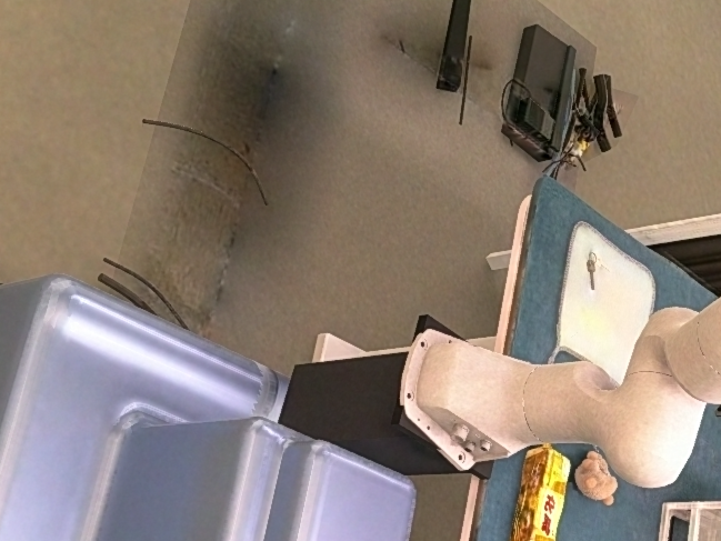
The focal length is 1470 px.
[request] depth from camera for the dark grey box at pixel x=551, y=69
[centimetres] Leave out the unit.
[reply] 354
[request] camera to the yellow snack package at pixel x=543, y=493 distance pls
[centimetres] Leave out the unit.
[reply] 221
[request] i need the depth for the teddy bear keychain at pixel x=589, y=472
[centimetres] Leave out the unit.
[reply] 230
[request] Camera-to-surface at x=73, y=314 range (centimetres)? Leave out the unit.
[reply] 213
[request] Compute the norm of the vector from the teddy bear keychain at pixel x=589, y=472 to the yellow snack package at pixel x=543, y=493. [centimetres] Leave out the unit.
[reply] 12
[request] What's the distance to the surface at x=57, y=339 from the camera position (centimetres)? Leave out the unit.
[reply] 211
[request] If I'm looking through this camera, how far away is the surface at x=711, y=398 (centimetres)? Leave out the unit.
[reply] 179
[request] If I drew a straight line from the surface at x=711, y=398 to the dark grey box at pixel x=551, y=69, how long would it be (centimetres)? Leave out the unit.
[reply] 187
